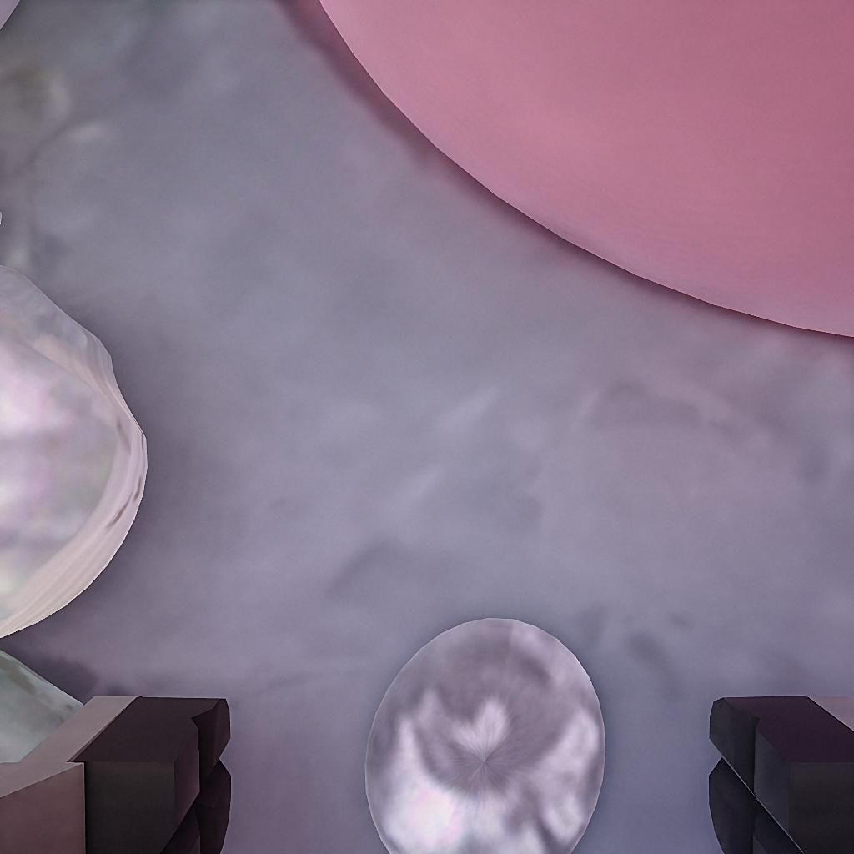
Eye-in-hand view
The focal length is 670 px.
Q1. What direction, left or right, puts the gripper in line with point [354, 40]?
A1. left

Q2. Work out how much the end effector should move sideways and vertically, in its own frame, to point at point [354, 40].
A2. 1.6 centimeters to the left and 9.7 centimeters up

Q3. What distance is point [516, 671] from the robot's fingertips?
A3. 1.3 centimeters

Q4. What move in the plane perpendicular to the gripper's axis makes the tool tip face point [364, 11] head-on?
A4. 1.3 centimeters to the left and 9.3 centimeters up

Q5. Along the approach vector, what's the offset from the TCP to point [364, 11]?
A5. 1.0 centimeters

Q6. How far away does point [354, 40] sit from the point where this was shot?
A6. 10.2 centimeters

